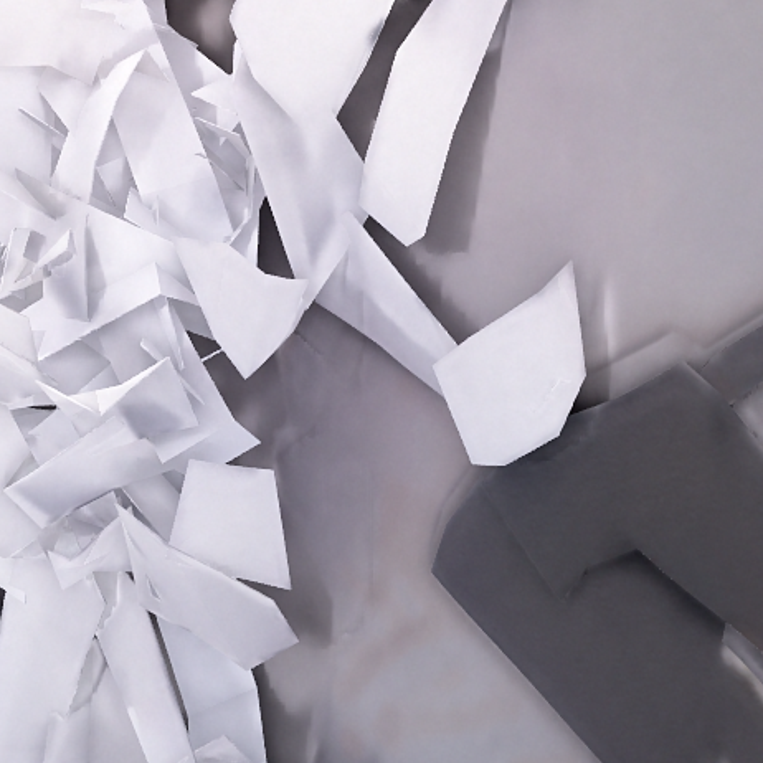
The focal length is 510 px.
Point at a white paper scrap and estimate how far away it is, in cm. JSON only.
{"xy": [527, 400], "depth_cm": 26.3}
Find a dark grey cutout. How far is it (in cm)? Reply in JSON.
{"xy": [666, 653], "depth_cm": 26.4}
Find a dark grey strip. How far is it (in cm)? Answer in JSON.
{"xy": [752, 354], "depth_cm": 26.9}
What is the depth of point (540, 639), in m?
0.282
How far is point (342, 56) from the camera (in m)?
0.329
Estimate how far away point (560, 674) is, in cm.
27.7
